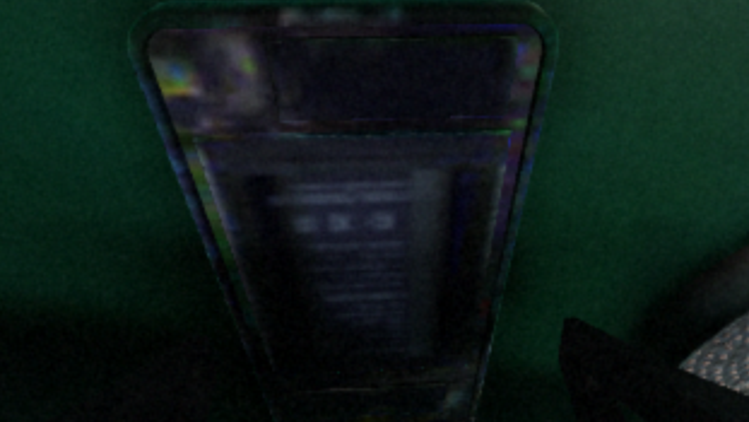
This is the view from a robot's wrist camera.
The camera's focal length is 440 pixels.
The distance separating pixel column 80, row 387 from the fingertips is 0.114 meters.
